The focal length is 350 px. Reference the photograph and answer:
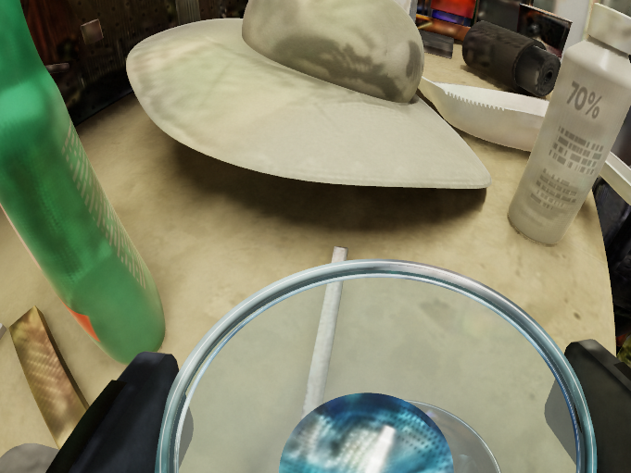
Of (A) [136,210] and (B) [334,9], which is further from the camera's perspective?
(A) [136,210]

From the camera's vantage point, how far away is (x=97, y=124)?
383 millimetres

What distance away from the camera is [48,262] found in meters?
0.114

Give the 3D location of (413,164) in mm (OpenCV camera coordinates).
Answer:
(57, -42, 195)

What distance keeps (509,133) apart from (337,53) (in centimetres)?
18.4

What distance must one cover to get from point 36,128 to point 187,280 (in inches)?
5.38

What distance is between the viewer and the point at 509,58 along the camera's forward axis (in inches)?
15.97

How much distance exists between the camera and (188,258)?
21.9 cm

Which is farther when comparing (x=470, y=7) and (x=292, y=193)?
(x=470, y=7)

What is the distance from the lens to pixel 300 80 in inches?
9.87

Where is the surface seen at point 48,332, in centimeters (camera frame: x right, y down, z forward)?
(-16.6, 5.8, 16.8)

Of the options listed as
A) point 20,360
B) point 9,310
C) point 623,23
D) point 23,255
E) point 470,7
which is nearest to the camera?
point 623,23

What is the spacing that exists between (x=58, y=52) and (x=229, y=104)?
0.302 meters

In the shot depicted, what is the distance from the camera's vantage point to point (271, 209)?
252 millimetres

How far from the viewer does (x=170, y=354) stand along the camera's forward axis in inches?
2.30

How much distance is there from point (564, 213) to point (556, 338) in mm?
87

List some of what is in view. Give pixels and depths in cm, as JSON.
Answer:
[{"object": "white dustpan", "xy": [510, 124], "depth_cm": 28.3}, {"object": "beige hat", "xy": [360, 75], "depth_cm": 24.9}, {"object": "small white bottle", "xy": [583, 110], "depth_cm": 15.2}, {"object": "dark foam roll", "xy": [519, 68], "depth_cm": 40.5}, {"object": "flat brown stick", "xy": [66, 407], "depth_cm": 13.3}]

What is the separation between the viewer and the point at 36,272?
0.209m
